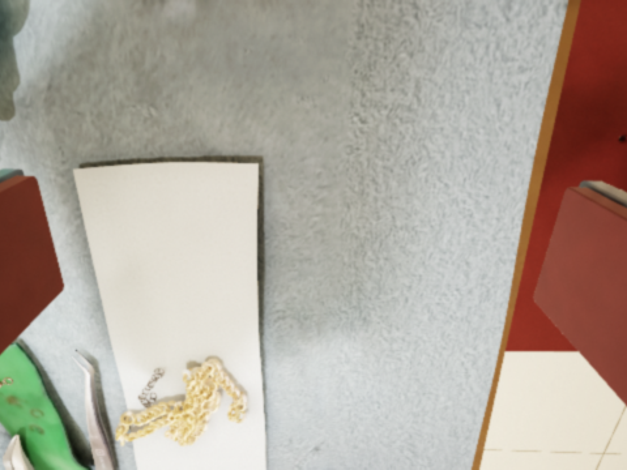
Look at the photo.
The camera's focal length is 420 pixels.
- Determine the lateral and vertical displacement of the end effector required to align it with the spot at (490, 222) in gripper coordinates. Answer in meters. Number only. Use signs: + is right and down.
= (+0.080, +0.036)
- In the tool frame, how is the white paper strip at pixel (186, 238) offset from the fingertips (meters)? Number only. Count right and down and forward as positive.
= (-0.049, +0.043, +0.091)
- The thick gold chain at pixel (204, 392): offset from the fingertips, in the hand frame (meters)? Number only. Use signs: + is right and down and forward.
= (-0.047, +0.125, +0.085)
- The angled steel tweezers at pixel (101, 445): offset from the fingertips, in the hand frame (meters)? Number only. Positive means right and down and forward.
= (-0.108, +0.166, +0.087)
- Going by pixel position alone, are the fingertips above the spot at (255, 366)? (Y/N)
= Y
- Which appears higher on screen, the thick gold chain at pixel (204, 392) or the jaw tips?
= the jaw tips
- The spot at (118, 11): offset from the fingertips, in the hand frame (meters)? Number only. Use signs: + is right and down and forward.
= (-0.065, -0.043, +0.097)
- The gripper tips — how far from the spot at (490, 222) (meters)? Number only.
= 0.129
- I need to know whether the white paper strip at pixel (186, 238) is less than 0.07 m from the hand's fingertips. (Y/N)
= N
